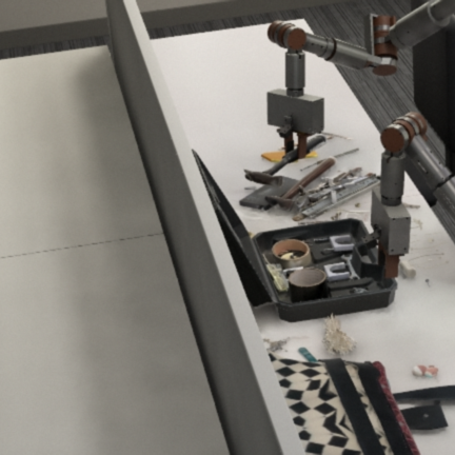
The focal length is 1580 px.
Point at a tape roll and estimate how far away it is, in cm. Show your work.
Location: (293, 263)
Endpoints: (272, 255), (309, 251)
Apparent size = √((309 - 272)² + (255 - 251)²) = 37 px
True size ≈ 8.5 cm
Depth = focal length × true size / apparent size = 1580 × 8.5 / 37 = 363.0 cm
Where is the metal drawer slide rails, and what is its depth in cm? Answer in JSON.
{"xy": [313, 209], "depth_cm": 387.6}
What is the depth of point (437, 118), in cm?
462.3
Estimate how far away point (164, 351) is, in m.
3.352
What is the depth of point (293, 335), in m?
3.364
